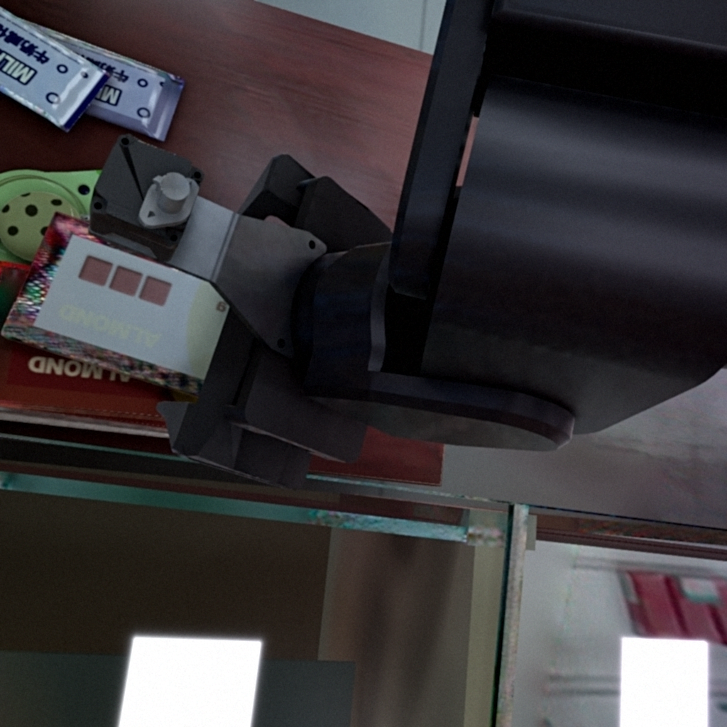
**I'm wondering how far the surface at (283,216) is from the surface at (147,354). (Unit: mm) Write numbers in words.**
One hundred one millimetres.

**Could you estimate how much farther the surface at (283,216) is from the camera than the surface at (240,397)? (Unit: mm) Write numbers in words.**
Fifty-six millimetres.

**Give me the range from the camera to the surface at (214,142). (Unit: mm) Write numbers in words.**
Four hundred eighty-seven millimetres.

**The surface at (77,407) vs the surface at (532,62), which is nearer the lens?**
The surface at (532,62).

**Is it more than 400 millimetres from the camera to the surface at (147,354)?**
Nope.

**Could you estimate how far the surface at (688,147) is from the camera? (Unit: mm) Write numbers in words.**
One hundred eight millimetres.

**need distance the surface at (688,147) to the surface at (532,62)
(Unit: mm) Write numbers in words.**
Thirty-five millimetres.

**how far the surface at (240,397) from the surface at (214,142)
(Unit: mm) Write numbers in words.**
Three hundred forty-five millimetres.

